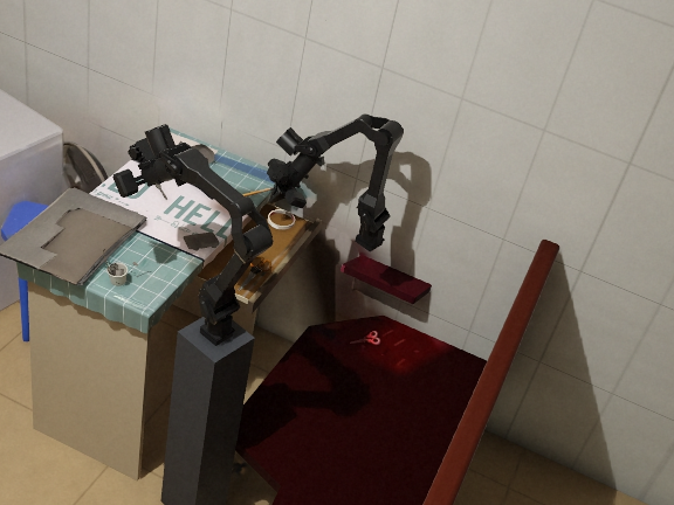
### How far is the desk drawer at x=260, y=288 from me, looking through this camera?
~2.73 m

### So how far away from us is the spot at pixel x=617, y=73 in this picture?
~2.46 m

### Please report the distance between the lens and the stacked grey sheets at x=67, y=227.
~2.63 m

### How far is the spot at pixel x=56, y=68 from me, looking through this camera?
~3.26 m

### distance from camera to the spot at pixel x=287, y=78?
~2.90 m

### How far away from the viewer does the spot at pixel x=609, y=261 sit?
~2.77 m

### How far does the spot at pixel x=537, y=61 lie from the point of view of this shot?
~2.53 m

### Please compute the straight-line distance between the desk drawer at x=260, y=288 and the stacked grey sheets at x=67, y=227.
~0.56 m

